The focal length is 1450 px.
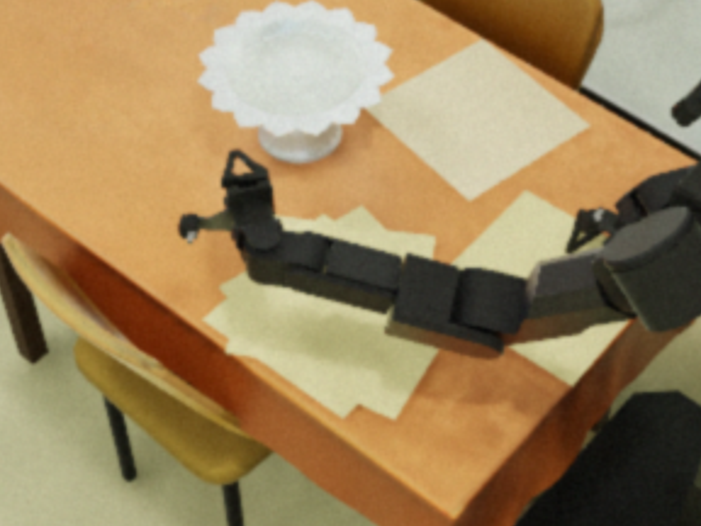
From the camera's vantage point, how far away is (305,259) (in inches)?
78.45

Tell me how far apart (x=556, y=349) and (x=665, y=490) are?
58.0 centimetres

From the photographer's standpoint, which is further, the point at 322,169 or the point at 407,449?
the point at 322,169

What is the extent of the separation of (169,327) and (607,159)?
78.3cm

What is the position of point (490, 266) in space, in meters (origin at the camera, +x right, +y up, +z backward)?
(0.221, -0.006, -2.281)

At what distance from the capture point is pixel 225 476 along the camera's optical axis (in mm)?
2401

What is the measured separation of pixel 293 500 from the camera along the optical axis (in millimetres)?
2879

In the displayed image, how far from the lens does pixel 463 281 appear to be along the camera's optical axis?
2.016 meters

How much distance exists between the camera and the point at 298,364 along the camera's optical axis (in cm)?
216.4

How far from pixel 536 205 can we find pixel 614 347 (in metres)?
0.294

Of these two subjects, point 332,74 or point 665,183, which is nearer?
point 665,183

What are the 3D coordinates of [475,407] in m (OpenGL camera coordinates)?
(0.184, -0.213, -2.119)

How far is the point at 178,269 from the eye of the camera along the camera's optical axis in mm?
2287

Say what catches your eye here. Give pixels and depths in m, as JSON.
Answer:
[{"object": "pedestal dish", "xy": [303, 108], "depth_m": 2.331}, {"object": "brown chair", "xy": [110, 368], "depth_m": 2.518}, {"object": "napkin", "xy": [478, 113], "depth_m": 2.501}]

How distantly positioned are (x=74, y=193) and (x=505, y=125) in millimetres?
730

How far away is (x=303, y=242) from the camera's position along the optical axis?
79.20 inches

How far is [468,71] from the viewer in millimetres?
2567
